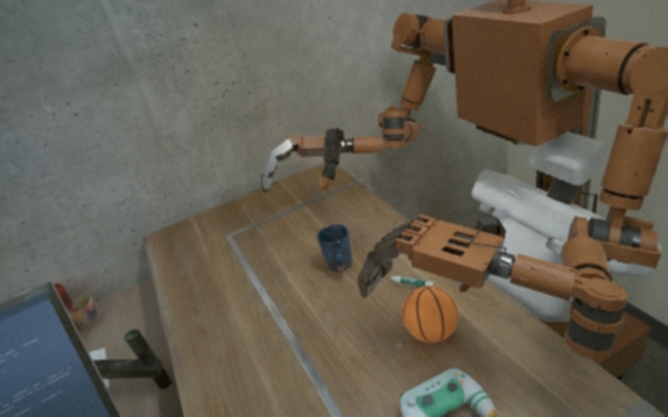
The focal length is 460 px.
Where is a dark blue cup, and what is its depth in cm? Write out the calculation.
Position in the image: (335, 252)
Endpoints: (321, 251), (350, 244)
Span in the image = √((350 − 321)² + (251 − 244)²) = 30 px
Physical span ≈ 7.8 cm
Distance = focal length × physical span ÷ span in the image = 460 × 7.8 ÷ 30 = 119.6 cm
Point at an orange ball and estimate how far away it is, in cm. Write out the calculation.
Position in the image: (431, 316)
Endpoints: (409, 293), (450, 334)
Span in the image = √((450 − 409)² + (334 − 293)²) = 58 px
Physical span ≈ 11.3 cm
Distance = focal length × physical span ÷ span in the image = 460 × 11.3 ÷ 58 = 89.6 cm
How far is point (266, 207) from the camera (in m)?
1.597
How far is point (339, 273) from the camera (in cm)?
123.5
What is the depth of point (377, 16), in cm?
165.2
